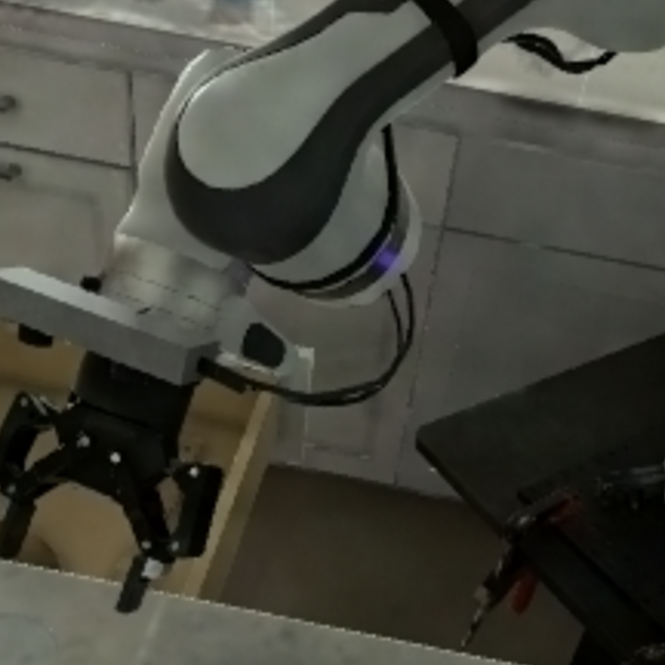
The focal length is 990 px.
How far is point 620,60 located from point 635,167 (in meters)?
0.205

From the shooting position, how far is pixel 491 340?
172.3 cm

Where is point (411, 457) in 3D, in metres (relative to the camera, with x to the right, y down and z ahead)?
(0.153, 0.246, 1.909)

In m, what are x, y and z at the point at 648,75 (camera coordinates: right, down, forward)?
(0.483, -0.385, 1.557)

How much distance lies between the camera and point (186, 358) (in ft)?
1.707

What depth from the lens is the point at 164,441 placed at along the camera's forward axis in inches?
24.22

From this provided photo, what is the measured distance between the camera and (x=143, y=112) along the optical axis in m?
1.599

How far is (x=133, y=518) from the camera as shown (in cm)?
60.4

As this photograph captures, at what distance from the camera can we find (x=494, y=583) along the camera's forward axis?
1.062m

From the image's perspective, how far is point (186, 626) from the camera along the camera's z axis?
68.8 cm

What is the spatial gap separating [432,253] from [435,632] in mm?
715

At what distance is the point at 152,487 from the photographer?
62.4cm

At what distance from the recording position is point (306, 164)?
0.488m

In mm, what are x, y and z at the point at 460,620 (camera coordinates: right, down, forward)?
(246, 555, 1845)

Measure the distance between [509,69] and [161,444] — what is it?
1.081m
